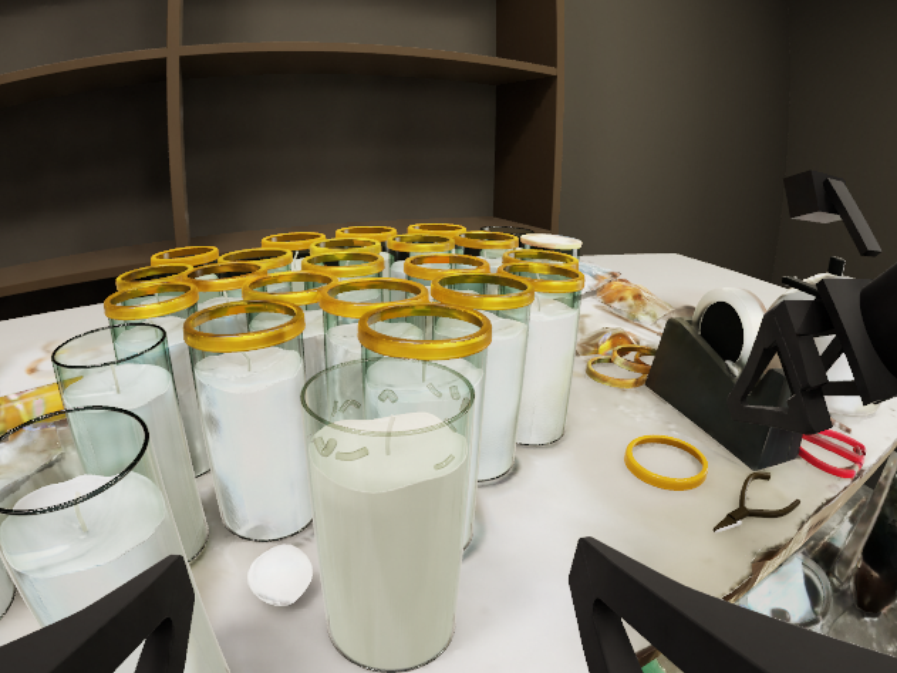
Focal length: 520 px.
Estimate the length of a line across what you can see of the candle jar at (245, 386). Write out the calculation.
Physical size ≈ 15.7 cm
Edge pixels: (242, 300), (251, 540)
Apparent size = √((251 − 242)² + (540 − 300)²) = 240 px
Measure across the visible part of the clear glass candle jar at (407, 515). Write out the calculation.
Physical size ≈ 6.4 cm
Edge pixels: (313, 515), (466, 515)
Apparent size = 466 − 313 = 153 px
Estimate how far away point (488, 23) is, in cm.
150.7
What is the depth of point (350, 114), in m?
1.474
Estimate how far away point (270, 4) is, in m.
1.249
